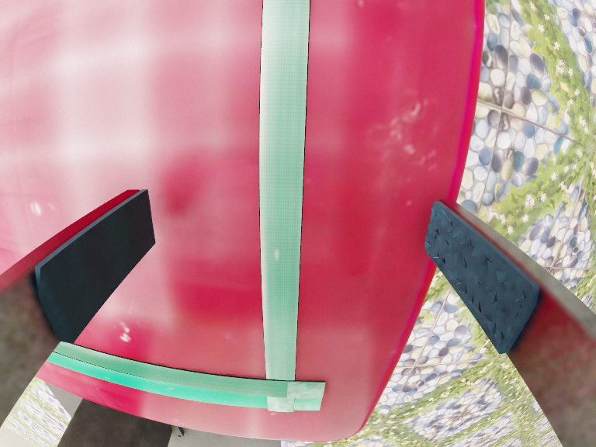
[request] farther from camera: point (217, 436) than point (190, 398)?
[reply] yes
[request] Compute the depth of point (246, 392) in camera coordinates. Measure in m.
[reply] 0.147 m
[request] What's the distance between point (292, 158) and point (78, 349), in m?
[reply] 0.176 m
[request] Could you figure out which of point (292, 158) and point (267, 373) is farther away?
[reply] point (267, 373)
